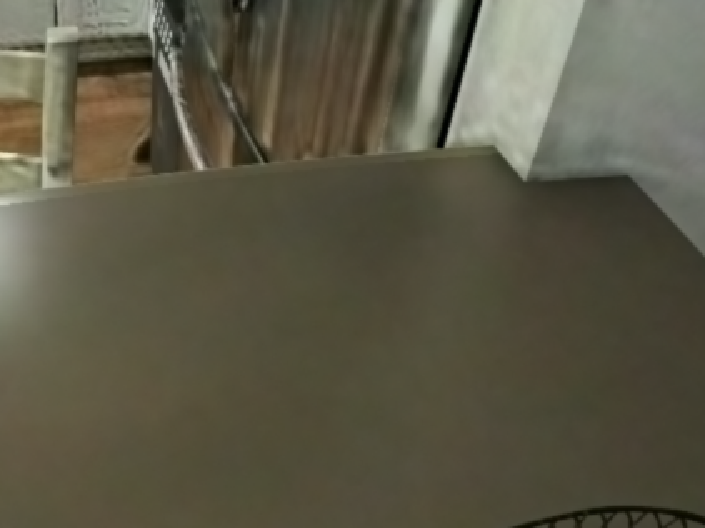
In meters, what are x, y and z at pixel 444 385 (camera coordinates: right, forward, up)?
(0.052, 0.462, -0.068)

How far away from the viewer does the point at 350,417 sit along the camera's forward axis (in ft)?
1.421

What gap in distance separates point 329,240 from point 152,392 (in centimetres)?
17.1

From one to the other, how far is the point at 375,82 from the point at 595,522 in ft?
1.482

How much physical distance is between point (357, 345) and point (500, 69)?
293 mm

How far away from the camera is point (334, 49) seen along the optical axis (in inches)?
31.00

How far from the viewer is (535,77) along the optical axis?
0.607 metres

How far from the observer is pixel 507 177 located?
0.641 m

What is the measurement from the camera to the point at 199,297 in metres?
0.483

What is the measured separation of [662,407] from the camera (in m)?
0.476

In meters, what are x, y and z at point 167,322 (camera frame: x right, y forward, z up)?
(-0.105, 0.463, -0.033)

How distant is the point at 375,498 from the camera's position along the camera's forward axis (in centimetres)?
39.6

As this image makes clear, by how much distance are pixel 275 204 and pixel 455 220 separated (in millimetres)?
127

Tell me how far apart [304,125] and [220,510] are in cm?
57.0

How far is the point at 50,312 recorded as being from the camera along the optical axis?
454 mm

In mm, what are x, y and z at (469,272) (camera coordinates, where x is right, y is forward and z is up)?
(77, 542, -5)

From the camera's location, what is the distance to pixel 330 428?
0.425m
